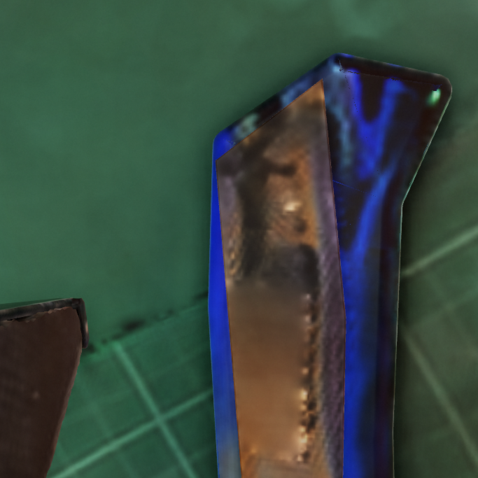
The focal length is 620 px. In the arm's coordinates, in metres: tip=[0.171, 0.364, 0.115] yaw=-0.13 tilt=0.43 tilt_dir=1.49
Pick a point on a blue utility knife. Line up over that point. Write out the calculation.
Blue utility knife: pixel (341, 230)
Going straight down, the gripper lands at: (303, 294)
Offset right in the picture ≈ 0.007 m
Offset up in the picture ≈ 0.011 m
Picture right, in the arm's axes = (cos(yaw), sin(yaw)) = (cos(-0.13), sin(-0.13)) = (0.992, -0.130)
Picture up, in the arm's axes = (-sin(yaw), cos(yaw)) = (0.130, 0.992)
Move = offset right × picture right + offset up × picture up = 0.007 × (0.992, -0.130) + 0.011 × (0.130, 0.992) = (0.008, 0.010) m
Goal = tip + move = (0.171, 0.364) + (0.008, 0.010) = (0.179, 0.374) m
Distance to move = √(0.008² + 0.010²) = 0.013 m
Lined up to begin with (within 0.02 m)? 0.013 < 0.02, so yes
